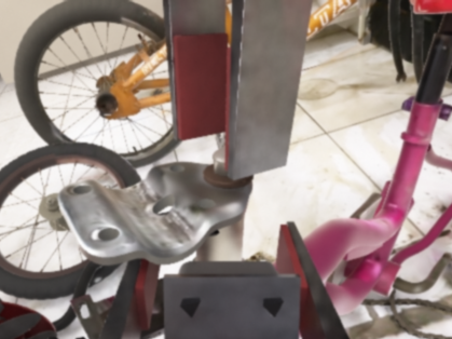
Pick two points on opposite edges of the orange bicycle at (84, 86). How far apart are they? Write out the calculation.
Actual size: about 31.1 cm
Opposite edges: (17, 97), (146, 77)
Size in pixels = sqrt((146 - 17)^2 + (97 - 77)^2) = 131 px
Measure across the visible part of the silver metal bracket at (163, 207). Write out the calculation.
Actual size: about 6.7 cm
Opposite edges: (62, 214), (247, 203)
Size in pixels = sqrt((247 - 62)^2 + (214 - 203)^2) = 185 px
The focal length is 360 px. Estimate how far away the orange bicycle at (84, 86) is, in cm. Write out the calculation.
Distance from the camera = focal length * actual size / size in pixels = 360 * 31.1 / 131 = 85.5 cm
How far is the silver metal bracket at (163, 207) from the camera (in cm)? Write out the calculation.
Distance from the camera = focal length * actual size / size in pixels = 360 * 6.7 / 185 = 13.0 cm
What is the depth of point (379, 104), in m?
1.006
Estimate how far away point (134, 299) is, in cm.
12.7
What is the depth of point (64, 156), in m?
0.872
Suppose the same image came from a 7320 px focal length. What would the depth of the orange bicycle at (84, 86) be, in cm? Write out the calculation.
Distance from the camera = focal length * actual size / size in pixels = 7320 * 31.1 / 131 = 1737.8 cm
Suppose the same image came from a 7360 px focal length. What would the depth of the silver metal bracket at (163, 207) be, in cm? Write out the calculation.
Distance from the camera = focal length * actual size / size in pixels = 7360 * 6.7 / 185 = 266.6 cm
